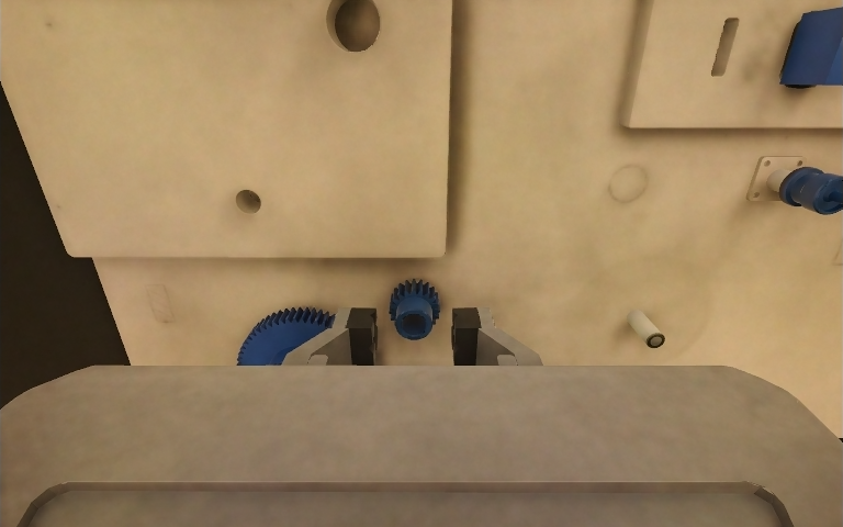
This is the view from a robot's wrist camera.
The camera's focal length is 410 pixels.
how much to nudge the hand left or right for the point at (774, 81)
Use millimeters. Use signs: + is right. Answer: 124
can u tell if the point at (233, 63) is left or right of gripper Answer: left
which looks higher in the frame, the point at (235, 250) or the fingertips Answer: the point at (235, 250)
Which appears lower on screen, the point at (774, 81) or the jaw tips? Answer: the jaw tips
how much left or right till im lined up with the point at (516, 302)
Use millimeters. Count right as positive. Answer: 46
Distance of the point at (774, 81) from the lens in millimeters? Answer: 142
